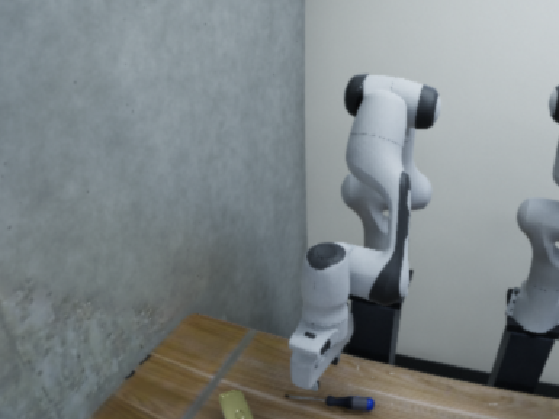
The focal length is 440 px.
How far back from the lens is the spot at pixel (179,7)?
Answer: 105.1 centimetres.
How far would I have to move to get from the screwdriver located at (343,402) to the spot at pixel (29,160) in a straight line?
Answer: 84.0 centimetres.
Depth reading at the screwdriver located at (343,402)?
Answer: 92.8 centimetres.
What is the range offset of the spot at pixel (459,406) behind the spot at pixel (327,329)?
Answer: 12.8 centimetres.
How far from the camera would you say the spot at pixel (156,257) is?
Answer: 114.6 centimetres.
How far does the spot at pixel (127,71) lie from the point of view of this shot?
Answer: 94.9 centimetres.
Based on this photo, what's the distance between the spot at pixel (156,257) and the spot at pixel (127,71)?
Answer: 48.2 centimetres.
